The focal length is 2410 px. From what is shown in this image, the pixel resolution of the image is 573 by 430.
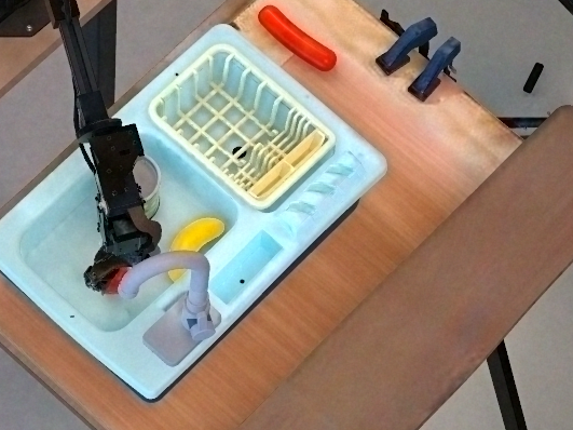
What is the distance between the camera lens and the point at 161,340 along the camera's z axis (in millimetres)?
2537

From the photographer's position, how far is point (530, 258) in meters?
2.61

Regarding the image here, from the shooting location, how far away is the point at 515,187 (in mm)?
2644

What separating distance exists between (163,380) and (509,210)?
1.402ft

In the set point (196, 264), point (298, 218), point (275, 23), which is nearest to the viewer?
point (196, 264)

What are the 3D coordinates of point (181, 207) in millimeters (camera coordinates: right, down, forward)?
(-117, -8, 2681)

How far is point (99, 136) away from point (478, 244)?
0.45m

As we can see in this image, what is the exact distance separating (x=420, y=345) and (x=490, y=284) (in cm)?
10.7

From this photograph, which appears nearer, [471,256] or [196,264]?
[196,264]

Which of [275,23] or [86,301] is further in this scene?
[275,23]

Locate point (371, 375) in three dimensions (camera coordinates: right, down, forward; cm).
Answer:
(9.0, 16.9, 253.3)

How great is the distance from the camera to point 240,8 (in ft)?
9.33

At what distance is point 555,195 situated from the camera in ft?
8.68

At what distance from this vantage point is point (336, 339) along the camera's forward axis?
254.8 centimetres

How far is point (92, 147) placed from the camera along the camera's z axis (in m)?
2.44

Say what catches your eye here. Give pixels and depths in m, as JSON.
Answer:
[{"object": "yellow dish rack", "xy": [256, 197], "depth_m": 2.622}, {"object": "yellow banana", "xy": [183, 240], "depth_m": 2.631}, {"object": "gray faucet", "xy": [199, 283], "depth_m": 2.446}]

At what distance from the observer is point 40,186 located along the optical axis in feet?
8.58

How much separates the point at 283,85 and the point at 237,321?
0.27 metres
